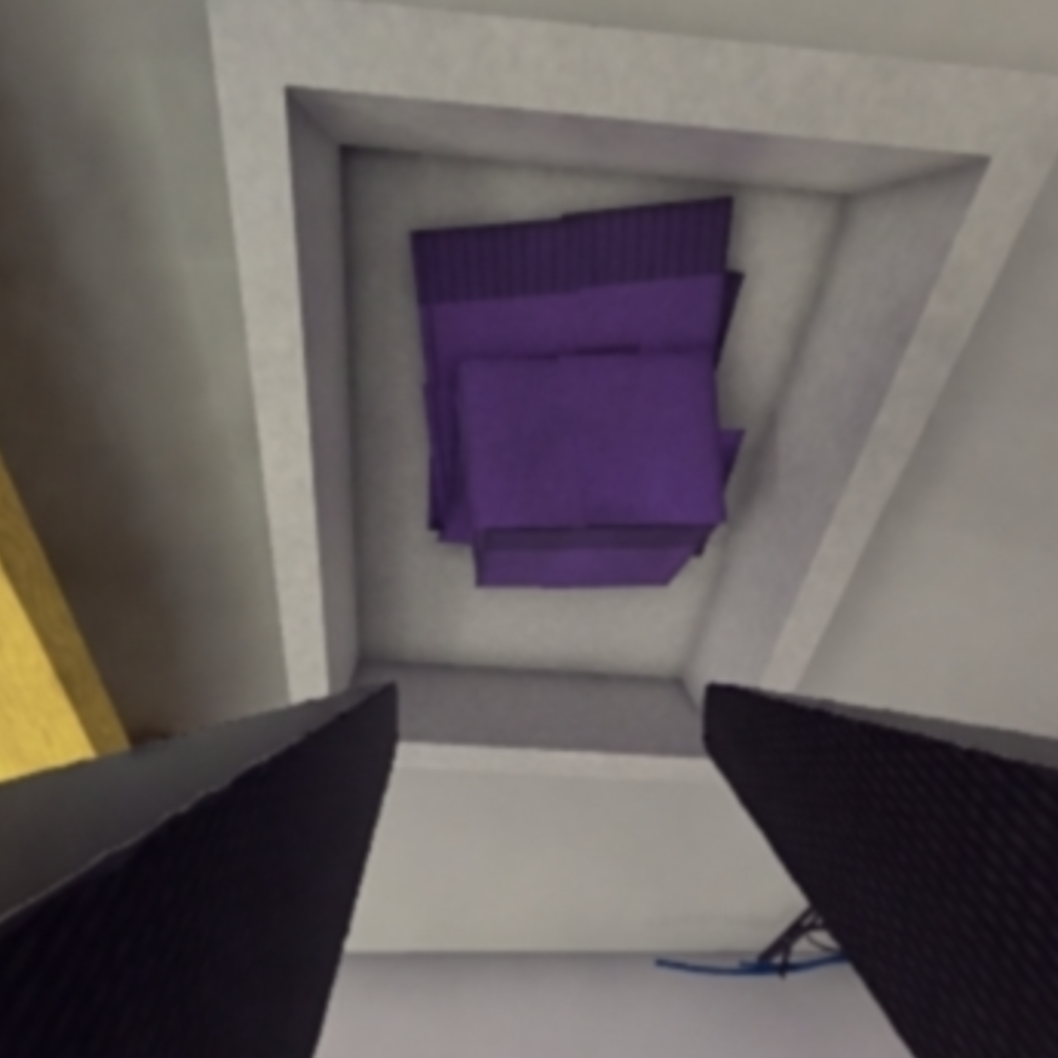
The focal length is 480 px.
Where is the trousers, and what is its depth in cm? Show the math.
Position in the image: (519, 415)
Endpoints: (573, 211), (597, 588)
Size in pixels = sqrt((597 - 573)**2 + (588 - 211)**2) = 378 px
Real size ~ 19.8 cm
Distance = focal length * real size / size in pixels = 480 * 19.8 / 378 = 25.1 cm
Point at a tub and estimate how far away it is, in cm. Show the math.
Position in the image: (820, 219)
Endpoints: (569, 775), (649, 31)
Size in pixels = sqrt((649 - 569)**2 + (775 - 31)**2) = 748 px
Real size ~ 34.0 cm
Distance = focal length * real size / size in pixels = 480 * 34.0 / 748 = 21.8 cm
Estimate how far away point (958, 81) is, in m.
0.156
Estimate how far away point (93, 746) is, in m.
0.252
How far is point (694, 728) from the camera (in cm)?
31.7
